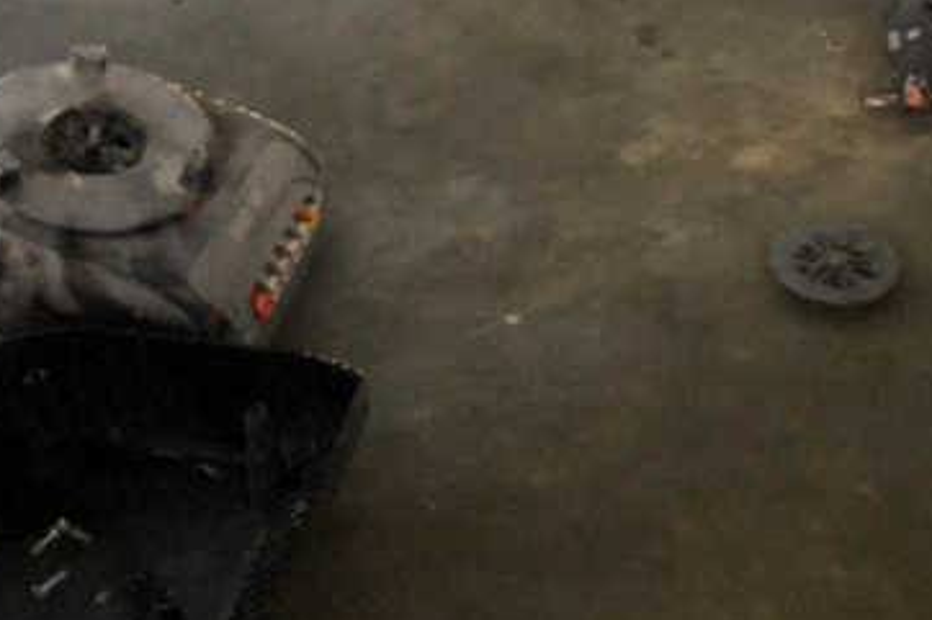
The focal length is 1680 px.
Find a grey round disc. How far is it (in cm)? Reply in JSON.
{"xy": [807, 258], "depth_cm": 77.8}
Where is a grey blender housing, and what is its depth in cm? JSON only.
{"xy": [173, 245], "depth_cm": 72.8}
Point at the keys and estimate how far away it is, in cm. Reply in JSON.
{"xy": [922, 24], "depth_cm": 90.8}
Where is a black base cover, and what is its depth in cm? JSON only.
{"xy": [191, 451], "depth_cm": 70.9}
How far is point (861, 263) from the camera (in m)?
0.77
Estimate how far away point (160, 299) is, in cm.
70.7
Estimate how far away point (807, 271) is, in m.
0.77
